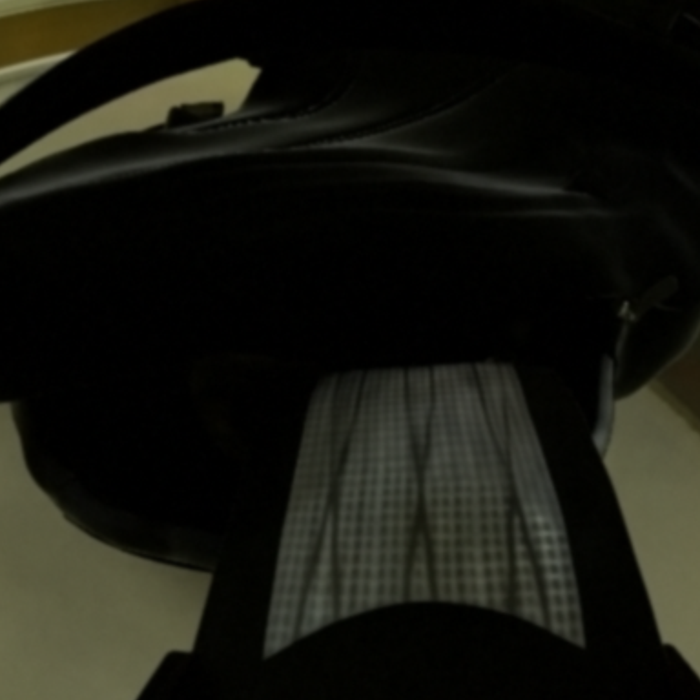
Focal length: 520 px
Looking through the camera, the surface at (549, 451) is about 110 mm away.
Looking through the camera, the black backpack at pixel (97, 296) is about 97 mm away.
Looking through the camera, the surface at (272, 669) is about 78 mm away.
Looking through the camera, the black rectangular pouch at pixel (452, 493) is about 102 mm away.
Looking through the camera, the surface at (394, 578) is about 89 mm away.
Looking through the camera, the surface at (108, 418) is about 253 mm away.
